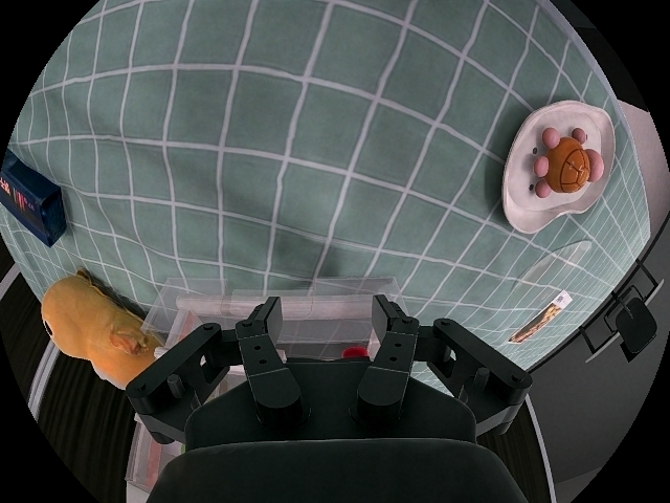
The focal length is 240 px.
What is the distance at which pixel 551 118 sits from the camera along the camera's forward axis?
10.1 cm

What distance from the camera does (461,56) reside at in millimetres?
88

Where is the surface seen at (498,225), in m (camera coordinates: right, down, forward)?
(0.137, -0.021, 0.164)

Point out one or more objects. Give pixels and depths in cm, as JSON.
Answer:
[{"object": "turtle toy", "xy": [565, 153], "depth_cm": 9.8}, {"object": "picture card", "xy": [542, 320], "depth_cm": 29.4}]

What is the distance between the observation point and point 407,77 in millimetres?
99

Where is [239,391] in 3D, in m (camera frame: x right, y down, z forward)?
(-0.029, 0.043, 0.060)

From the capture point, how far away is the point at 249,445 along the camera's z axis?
0.87 inches

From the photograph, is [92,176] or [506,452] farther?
[506,452]

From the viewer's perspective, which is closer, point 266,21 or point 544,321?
point 266,21

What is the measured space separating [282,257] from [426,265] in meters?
0.117

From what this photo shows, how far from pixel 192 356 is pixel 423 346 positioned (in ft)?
0.328

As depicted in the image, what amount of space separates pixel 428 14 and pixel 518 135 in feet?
0.292

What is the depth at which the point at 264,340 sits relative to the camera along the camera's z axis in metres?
0.082

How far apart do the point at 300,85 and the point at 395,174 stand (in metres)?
0.076

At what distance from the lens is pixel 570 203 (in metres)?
0.145

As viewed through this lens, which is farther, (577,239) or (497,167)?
(577,239)

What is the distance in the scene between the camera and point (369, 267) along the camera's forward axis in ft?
0.602

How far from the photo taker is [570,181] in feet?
0.339
